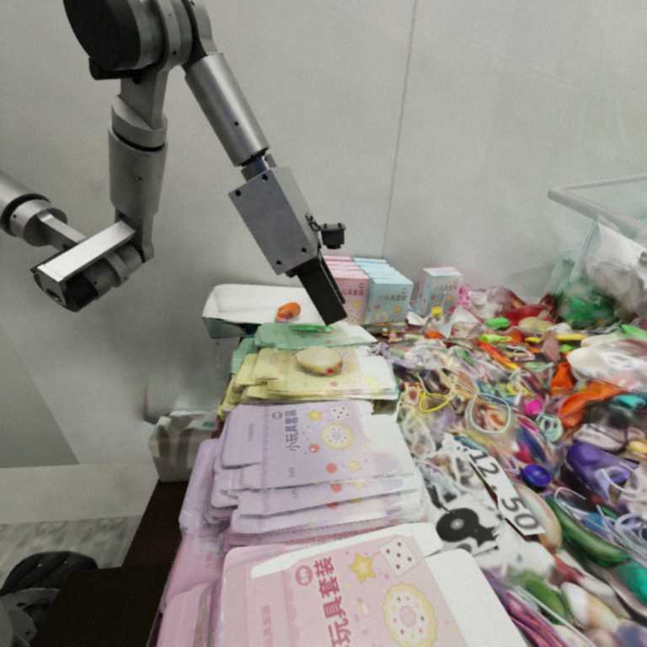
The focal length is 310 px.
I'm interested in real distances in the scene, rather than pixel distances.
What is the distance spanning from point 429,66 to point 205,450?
620mm

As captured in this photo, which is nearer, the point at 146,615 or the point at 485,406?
the point at 485,406

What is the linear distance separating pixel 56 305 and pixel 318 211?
56.3 centimetres

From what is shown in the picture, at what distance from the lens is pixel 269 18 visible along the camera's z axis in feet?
1.44

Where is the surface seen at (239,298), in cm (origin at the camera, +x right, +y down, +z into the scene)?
(-16.2, -4.8, 59.1)

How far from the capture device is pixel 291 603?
0.16 m

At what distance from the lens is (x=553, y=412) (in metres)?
0.32

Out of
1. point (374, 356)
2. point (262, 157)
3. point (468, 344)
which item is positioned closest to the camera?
point (262, 157)

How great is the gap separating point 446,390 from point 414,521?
0.15 meters

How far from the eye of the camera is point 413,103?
0.50 meters

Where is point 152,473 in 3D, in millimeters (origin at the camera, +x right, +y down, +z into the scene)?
(-494, 431, 882)

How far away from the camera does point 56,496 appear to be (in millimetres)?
902

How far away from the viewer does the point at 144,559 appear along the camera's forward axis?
59.5cm

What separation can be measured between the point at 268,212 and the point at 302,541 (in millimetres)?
251

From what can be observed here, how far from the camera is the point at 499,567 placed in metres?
0.20

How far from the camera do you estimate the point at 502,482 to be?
22.8 cm

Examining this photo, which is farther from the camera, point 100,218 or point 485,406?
point 100,218
